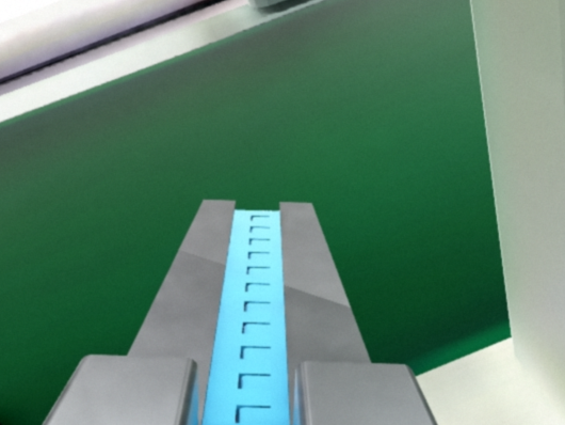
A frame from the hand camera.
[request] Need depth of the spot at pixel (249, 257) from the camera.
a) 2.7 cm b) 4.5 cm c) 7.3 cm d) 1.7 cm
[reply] c)
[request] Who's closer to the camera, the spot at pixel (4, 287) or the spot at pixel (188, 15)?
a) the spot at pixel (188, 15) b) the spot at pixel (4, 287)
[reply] b)
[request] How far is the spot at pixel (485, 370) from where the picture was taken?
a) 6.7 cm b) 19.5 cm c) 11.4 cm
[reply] b)
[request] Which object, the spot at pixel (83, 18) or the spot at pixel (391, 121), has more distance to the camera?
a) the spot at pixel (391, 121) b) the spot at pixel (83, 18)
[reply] b)
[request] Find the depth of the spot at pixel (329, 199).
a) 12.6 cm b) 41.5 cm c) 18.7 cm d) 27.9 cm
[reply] d)
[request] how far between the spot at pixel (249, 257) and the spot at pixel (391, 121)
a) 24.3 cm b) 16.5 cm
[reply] a)
